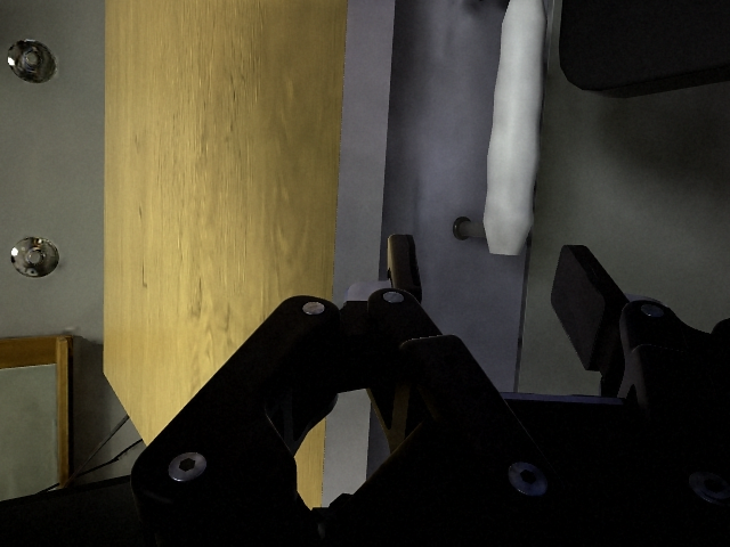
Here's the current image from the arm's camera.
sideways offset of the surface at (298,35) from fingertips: Left 75 millimeters
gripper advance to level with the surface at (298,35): 139 millimeters
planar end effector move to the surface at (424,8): Left 10 millimeters, then up 69 millimeters
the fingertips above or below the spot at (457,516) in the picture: Above
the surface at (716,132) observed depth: 478 millimeters
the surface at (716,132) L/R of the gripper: Right
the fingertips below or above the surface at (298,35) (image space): Below
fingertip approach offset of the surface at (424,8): 161 millimeters
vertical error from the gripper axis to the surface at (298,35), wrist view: Up 57 millimeters
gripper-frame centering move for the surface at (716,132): Right 268 millimeters, then down 35 millimeters
